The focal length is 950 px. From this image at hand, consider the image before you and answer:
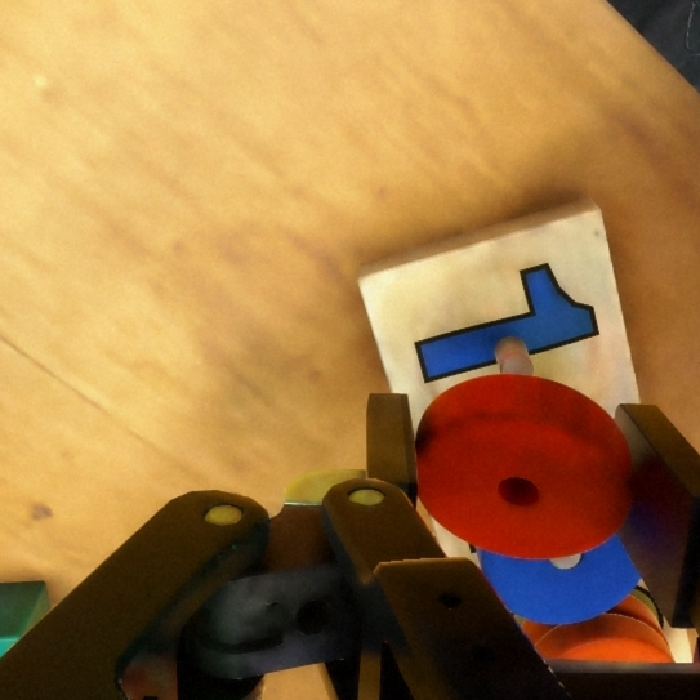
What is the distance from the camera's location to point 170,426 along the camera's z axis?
229 millimetres

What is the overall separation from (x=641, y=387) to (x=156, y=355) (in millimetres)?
115

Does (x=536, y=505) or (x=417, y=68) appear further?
(x=417, y=68)

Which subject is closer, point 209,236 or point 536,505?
point 536,505

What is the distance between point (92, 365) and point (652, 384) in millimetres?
133

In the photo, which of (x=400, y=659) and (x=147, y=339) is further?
(x=147, y=339)

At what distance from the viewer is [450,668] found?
8.5cm

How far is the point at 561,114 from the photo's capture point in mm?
204

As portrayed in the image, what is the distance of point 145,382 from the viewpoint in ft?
0.737

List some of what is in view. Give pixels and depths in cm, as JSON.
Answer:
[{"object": "red disc", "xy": [529, 449], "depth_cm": 14.9}]

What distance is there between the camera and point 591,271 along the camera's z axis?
20.3 cm

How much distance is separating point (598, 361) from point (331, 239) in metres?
0.065

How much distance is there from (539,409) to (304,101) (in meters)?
0.093

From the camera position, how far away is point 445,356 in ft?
0.687

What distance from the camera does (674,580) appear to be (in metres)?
0.139

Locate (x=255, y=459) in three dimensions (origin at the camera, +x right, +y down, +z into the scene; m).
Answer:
(-0.023, 0.027, 0.232)

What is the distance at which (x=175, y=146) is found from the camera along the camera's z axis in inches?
8.10

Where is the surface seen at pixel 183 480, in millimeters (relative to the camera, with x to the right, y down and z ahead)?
(-41, 32, 234)
